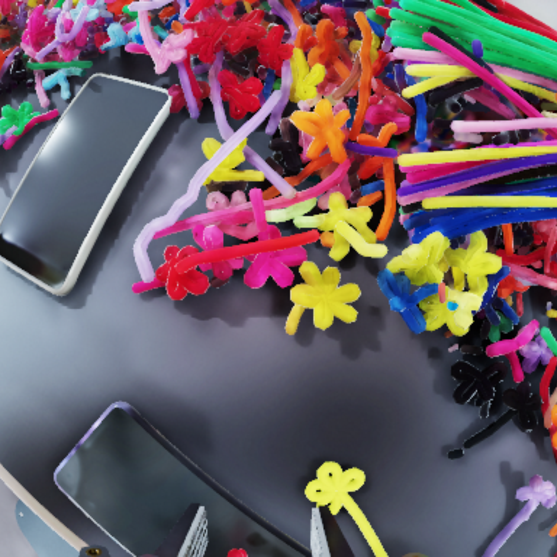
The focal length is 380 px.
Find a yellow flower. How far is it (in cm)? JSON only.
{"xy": [328, 295], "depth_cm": 20.7}
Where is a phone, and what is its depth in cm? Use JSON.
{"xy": [108, 132], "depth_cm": 23.6}
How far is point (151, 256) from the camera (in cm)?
23.0
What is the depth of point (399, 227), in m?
0.238
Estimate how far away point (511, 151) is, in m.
0.167
